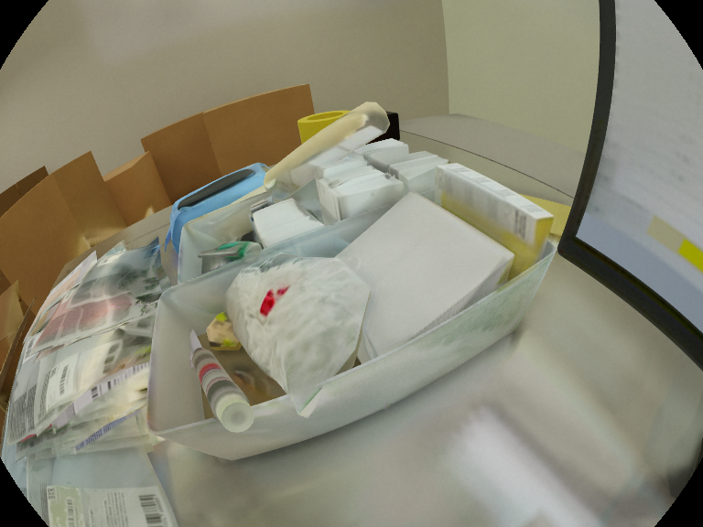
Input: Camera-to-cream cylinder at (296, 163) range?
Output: 24.9cm.
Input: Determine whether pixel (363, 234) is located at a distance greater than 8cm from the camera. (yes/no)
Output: Yes.
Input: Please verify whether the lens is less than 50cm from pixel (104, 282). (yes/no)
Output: Yes.
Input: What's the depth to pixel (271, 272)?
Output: 16.6cm.
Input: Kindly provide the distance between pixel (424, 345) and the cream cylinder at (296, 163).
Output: 20.2cm.
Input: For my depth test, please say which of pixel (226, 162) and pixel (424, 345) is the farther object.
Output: Pixel (226, 162).
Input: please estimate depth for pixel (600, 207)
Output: 8.7cm.
